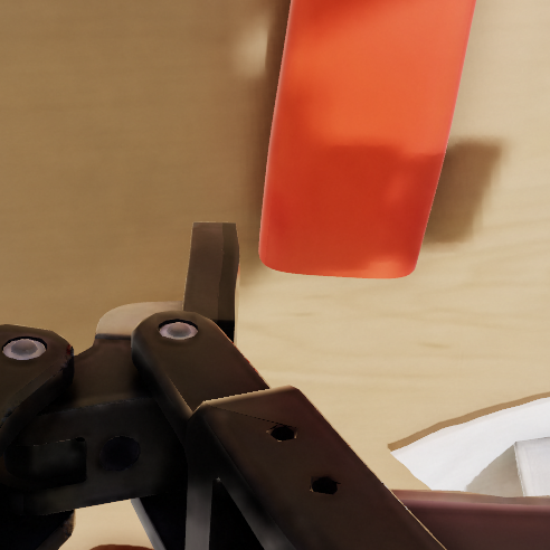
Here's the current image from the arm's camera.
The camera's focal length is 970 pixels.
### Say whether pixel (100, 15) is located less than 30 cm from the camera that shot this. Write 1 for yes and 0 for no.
1

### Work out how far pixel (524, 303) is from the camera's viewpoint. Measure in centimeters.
The depth is 28.2 cm.

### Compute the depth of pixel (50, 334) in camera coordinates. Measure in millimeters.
Roughly 118 mm.

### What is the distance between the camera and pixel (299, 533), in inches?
It's roughly 3.3 in from the lens.

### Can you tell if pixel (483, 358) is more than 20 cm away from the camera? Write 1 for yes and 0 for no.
1

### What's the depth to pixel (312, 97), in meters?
That's 0.207 m.

